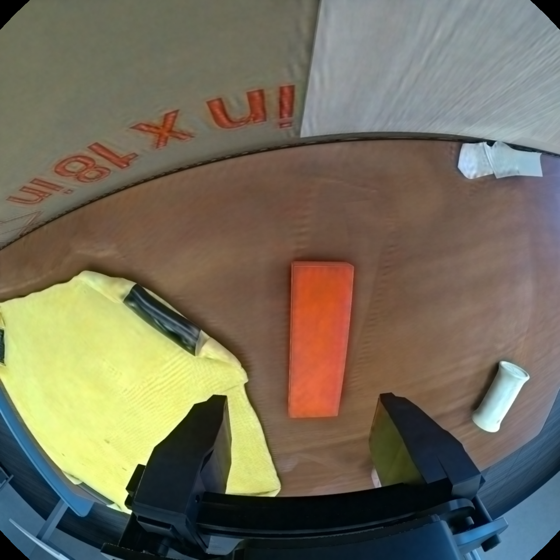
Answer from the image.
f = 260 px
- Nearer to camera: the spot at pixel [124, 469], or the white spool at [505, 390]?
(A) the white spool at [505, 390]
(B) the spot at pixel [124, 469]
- (A) the white spool at [505, 390]
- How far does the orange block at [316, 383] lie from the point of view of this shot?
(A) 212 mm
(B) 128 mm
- (B) 128 mm
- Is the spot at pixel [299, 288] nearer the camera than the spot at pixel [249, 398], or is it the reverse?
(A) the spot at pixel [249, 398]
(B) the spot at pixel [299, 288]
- (B) the spot at pixel [299, 288]
